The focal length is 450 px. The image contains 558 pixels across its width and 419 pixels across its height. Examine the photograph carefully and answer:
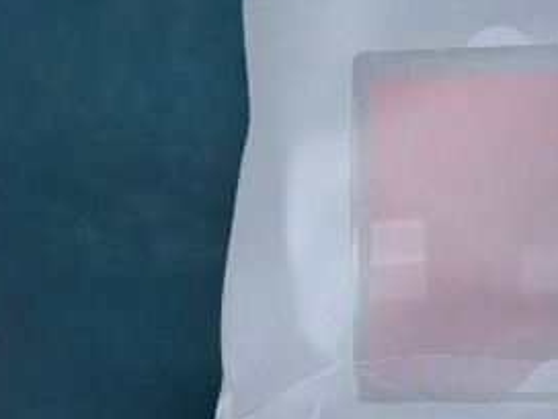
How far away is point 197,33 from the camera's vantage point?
167 millimetres

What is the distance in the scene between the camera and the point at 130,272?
17.2 centimetres

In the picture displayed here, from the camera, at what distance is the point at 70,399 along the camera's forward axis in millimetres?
175

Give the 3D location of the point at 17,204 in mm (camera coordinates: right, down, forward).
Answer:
(-101, -1, 170)

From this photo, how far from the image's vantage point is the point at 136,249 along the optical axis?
0.564ft

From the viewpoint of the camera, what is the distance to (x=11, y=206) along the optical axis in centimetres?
17.0

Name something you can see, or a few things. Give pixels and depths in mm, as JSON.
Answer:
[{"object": "translucent white bag", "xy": [538, 257], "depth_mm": 123}]

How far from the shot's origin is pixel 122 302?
17.3 cm

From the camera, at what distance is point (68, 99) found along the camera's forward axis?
16.8 cm

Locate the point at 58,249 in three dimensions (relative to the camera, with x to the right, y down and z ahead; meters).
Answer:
(-0.086, 0.016, 0.172)

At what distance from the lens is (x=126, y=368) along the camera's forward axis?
0.175 meters
